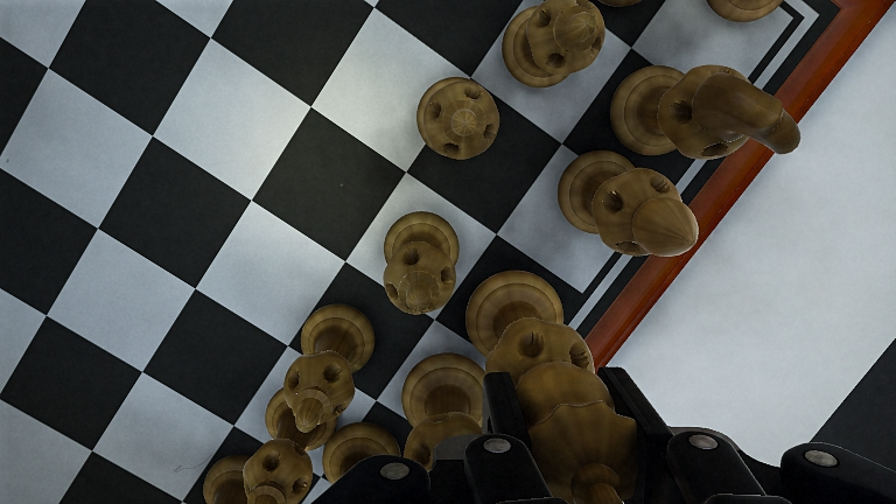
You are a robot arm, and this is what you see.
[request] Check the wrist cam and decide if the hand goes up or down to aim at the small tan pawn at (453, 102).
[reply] up
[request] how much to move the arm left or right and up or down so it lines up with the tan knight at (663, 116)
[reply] right 0.035 m and up 0.071 m
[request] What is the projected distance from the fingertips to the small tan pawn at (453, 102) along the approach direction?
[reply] ~0.029 m
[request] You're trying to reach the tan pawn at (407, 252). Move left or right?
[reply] left
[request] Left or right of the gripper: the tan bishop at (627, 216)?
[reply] right
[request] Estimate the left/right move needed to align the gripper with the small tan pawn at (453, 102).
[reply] left 0.024 m
